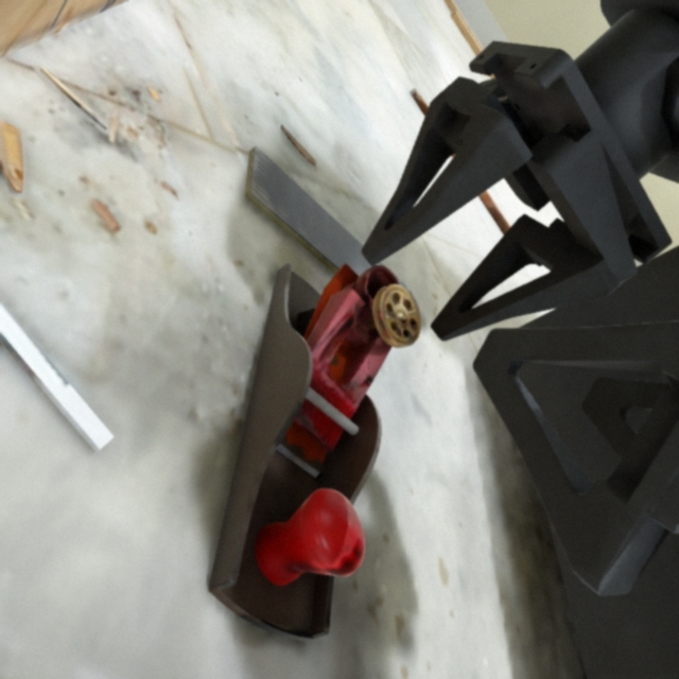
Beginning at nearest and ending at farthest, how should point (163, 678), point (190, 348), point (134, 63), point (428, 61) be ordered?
point (163, 678) < point (190, 348) < point (134, 63) < point (428, 61)

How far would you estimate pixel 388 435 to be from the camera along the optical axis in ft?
1.122

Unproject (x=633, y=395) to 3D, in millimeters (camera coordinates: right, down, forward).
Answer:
(112, 21, 231)

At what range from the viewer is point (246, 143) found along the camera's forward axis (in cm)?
37.3

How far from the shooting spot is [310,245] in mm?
365

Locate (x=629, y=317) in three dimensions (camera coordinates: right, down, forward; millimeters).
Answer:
(199, -15, 413)

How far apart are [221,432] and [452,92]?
17.1cm

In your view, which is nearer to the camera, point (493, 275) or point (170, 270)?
point (170, 270)

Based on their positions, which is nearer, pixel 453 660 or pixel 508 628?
pixel 453 660

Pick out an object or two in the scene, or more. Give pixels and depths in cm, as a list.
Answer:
- hand plane (315, 525): 19.9 cm
- white thin stick (29, 355): 18.2 cm
- sharpening stone (259, 189): 34.5 cm
- wood splinter (102, 124): 26.5 cm
- red lever cap (370, 299): 29.8 cm
- wooden stick (497, 213): 89.8 cm

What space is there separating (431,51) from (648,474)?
4.157 ft

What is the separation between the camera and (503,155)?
0.222 meters

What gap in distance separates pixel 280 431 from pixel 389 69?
0.723 meters

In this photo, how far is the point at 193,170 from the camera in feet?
1.018

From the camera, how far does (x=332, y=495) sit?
0.212 metres

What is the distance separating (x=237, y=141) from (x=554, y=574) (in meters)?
0.371

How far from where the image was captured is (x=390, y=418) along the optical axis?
1.160 feet

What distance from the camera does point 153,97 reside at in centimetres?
31.3
